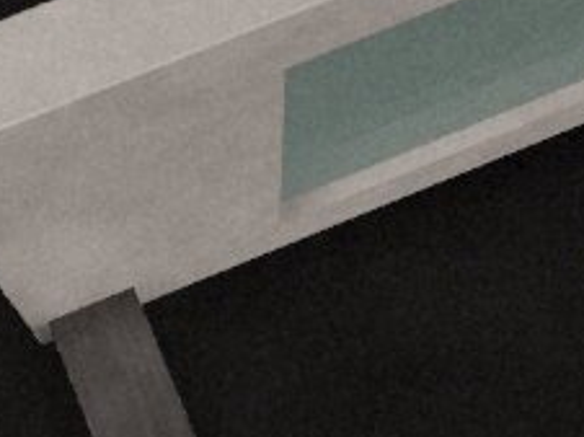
Prompt: I'd like the distance from the camera to point [146, 407]. Use cm.
Response: About 15.3 centimeters.

Prompt: I'd like to know the distance between the oven at pixel [71, 112] and point [169, 177]. Use cm.
Response: About 2.3 centimeters.

Prompt: Depth-wise, which is further back, point [179, 50] or point [572, 171]?
Response: Point [572, 171].

Prompt: Point [399, 179] and point [179, 50]: distance? Use cm.
Response: About 6.0 centimeters.

Prompt: closest to cam between point [399, 179] and the oven at pixel [71, 112]?
Response: The oven at pixel [71, 112].

